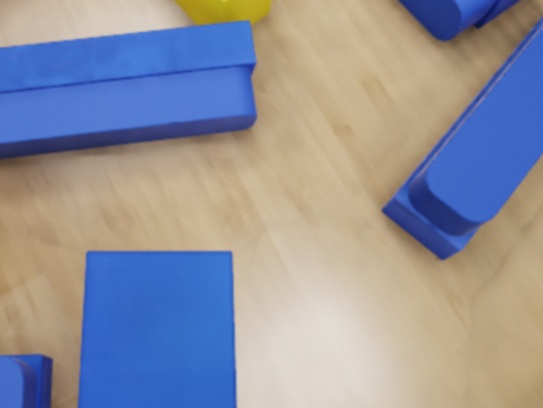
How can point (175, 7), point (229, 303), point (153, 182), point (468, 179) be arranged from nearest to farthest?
point (229, 303) → point (468, 179) → point (153, 182) → point (175, 7)

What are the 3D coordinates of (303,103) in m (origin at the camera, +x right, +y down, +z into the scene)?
(0.014, -0.045, 0.295)

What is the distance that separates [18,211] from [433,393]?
0.178 metres

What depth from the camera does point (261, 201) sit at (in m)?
0.279

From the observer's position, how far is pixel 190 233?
27.2 cm

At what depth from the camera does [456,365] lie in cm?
27.1

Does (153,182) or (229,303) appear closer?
(229,303)

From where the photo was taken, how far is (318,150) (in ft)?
0.949

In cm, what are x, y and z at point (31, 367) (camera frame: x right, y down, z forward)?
(-8.5, 5.8, 23.0)

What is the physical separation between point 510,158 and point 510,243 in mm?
48

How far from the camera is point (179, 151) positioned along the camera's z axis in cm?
28.1

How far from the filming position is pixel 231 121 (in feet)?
0.879

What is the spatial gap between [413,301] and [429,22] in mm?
125

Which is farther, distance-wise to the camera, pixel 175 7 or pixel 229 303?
pixel 175 7

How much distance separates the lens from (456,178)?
24.9 centimetres

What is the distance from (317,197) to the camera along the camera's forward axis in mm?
283

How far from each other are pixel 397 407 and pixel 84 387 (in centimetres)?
16.1
